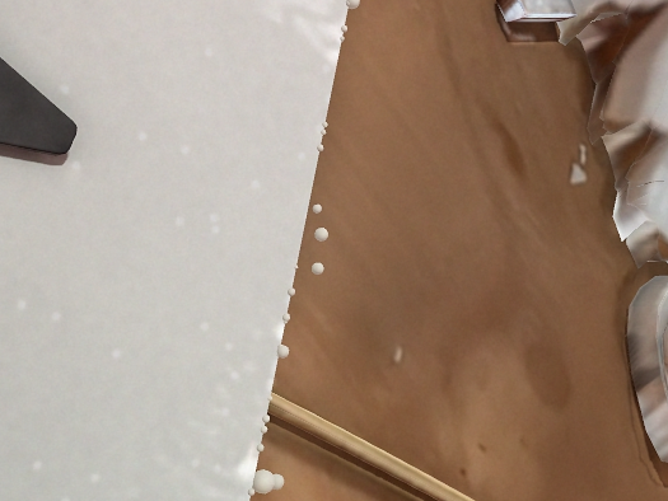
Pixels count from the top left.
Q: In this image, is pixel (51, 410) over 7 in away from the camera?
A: Yes.
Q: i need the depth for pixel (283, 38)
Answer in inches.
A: 10.8 in or so.
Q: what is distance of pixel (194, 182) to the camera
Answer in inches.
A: That's 10.2 in.
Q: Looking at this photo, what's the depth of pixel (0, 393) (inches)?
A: 9.3 in from the camera.
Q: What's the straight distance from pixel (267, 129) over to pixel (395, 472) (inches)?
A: They're about 4.4 in apart.
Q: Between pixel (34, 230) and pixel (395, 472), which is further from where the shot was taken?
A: Pixel (395, 472) is the more distant one.
